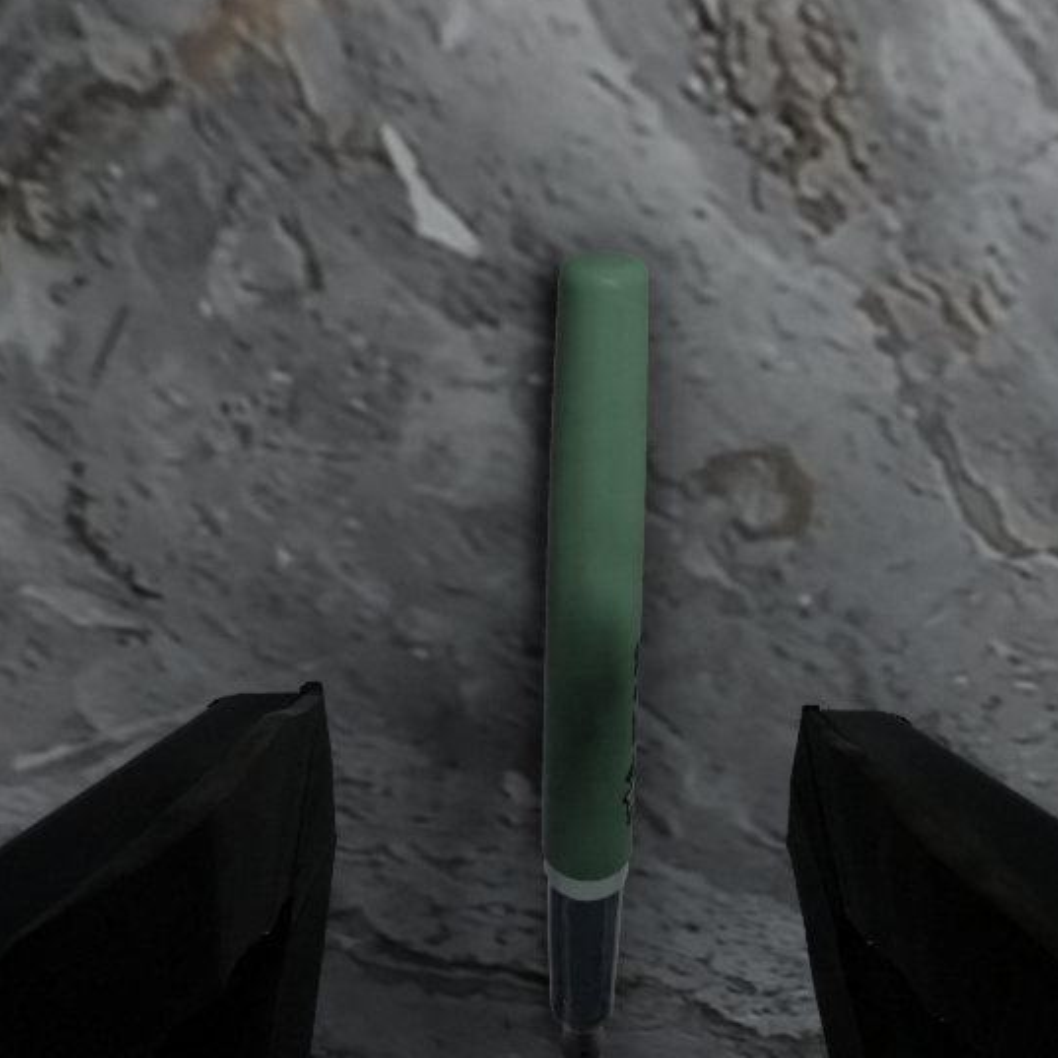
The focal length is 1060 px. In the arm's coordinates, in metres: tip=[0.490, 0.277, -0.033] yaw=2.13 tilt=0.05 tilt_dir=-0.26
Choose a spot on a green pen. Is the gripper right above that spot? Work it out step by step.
Green pen: pixel (594, 353)
Spot straight below the gripper: (571, 521)
Offset right in the picture ≈ 0.001 m
Offset up in the picture ≈ 0.019 m
Picture right, in the arm's axes = (cos(yaw), sin(yaw)) = (cos(2.13), sin(2.13)) = (-0.531, 0.848)
Picture up, in the arm's axes = (-sin(yaw), cos(yaw)) = (-0.848, -0.531)
Move = offset right × picture right + offset up × picture up = 0.001 × (-0.531, 0.848) + 0.019 × (-0.848, -0.531) = (-0.017, -0.009) m
Goal = tip + move = (0.490, 0.277) + (-0.017, -0.009) = (0.473, 0.268) m
Distance to move = √((-0.017)² + (-0.009)²) = 0.019 m
Lined up (within 0.02 m)? 0.019 < 0.02, so yes
